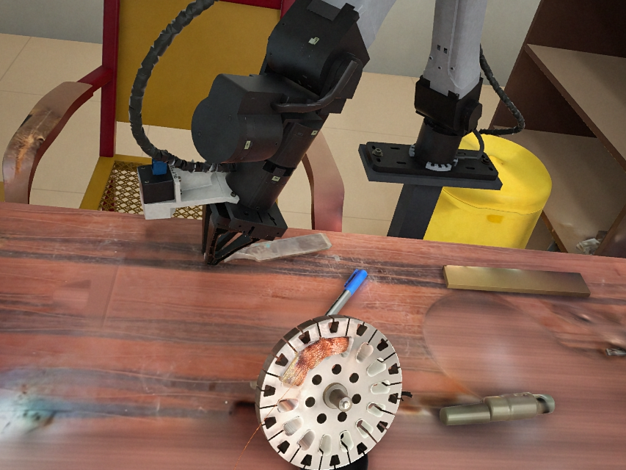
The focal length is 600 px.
Please compute the straight-line distance between the surface at x=475, y=407 and the flat metal strip near x=464, y=281. [centimetres] Tell me briefly.
Answer: Roughly 19.1 centimetres in a straight line.
Which one is more distant from the lens: the flat metal strip near x=464, y=281 or the slotted disc near x=297, y=379? Tell me briefly.
Answer: The flat metal strip, by depth.
Tell me how far into the scene the grey metal chisel near x=307, y=246 sits, measured from the camera. [centimetres] Tell me briefly.
Answer: Looks like 70.9 centimetres.
How far apart, point to point, are the slotted disc near x=297, y=379 and the grey metal chisel near x=307, y=246? [centimetres] Tell me briefly.
Answer: Straight line: 26.1 centimetres.
Quick one: depth of the surface at x=475, y=407? [centimetres] Answer in a sentence.
Answer: The surface at x=475, y=407 sits about 56.7 centimetres away.
Need the farther of the surface at x=214, y=264 and the surface at x=90, y=205 from the camera. Answer in a sentence.
Answer: The surface at x=90, y=205 is the farther one.
Which lies at a shorter distance from the camera: the surface at x=442, y=14 or the surface at x=166, y=172? Answer in a sentence.
Answer: The surface at x=166, y=172 sits closer.
what is distance of the surface at x=119, y=95 to the camera
[centimetres] Answer in a sentence.
Answer: It's roughly 125.1 centimetres from the lens.
